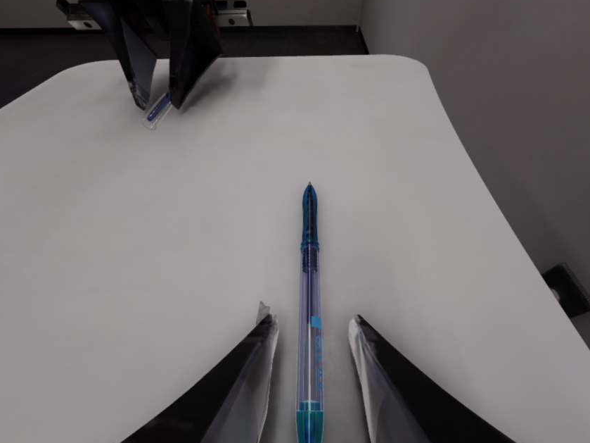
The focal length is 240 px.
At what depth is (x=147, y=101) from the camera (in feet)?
0.81

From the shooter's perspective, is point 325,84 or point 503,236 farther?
point 325,84

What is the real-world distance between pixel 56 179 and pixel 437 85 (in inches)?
44.30

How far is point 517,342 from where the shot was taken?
93mm

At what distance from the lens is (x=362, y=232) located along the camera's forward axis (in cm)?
13.8

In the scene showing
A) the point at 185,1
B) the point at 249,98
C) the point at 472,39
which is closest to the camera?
the point at 185,1

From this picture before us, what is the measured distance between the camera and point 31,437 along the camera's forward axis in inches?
3.38

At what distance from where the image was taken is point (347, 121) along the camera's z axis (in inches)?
8.74

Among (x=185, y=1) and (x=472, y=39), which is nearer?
(x=185, y=1)

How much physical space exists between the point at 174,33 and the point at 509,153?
68.6 centimetres

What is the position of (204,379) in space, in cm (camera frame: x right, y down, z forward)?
(-2.2, 4.0, 5.8)

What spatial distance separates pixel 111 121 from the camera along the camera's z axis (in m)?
0.24

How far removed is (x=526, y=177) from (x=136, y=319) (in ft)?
2.30

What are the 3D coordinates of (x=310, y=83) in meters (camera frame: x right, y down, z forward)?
(0.020, -0.154, 0.281)

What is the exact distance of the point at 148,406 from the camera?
0.293 feet

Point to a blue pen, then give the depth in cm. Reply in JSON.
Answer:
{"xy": [314, 421], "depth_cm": 7.4}

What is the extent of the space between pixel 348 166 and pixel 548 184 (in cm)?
52.5

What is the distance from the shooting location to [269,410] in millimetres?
85
